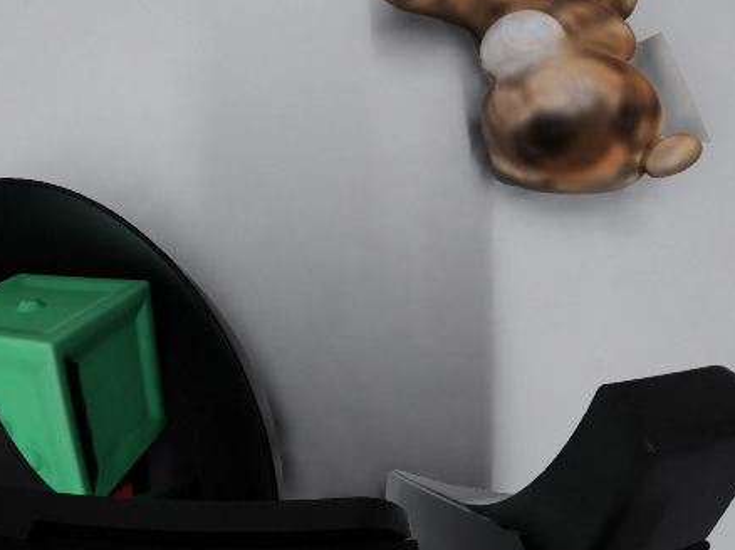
The spot at (734, 332) and the spot at (626, 104): which is further from the camera?
The spot at (734, 332)
The spot at (0, 188) and the spot at (296, 12): which is further from the camera?
The spot at (296, 12)
The brown striped plush toy at pixel (556, 41) and the spot at (301, 415): which is further from the camera?
The spot at (301, 415)
distance from camera to the spot at (450, 158) (centimeters)?
19 centimetres
The spot at (693, 354) — depth (centimeters)?
18 centimetres
